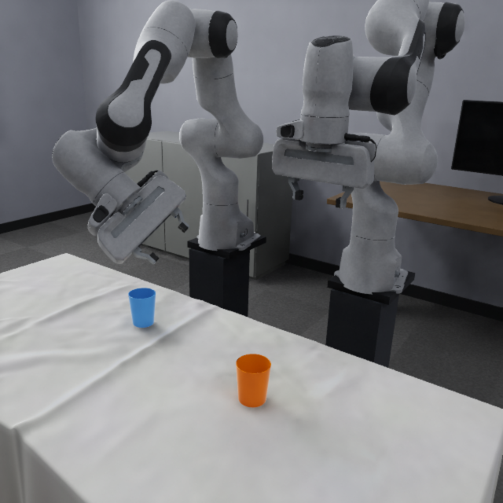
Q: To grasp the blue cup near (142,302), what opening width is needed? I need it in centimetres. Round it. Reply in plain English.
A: The span of the blue cup near (142,302) from edge to edge is 6 centimeters.
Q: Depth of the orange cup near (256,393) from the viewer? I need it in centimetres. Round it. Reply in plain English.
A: The camera is separated from the orange cup near (256,393) by 88 centimeters.
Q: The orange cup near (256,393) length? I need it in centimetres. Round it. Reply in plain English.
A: At full length, the orange cup near (256,393) measures close to 10 centimeters.
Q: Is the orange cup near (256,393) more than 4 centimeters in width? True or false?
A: True.
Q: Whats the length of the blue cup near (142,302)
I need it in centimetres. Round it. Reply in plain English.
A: Along its longest axis, the blue cup near (142,302) measures 10 centimeters.
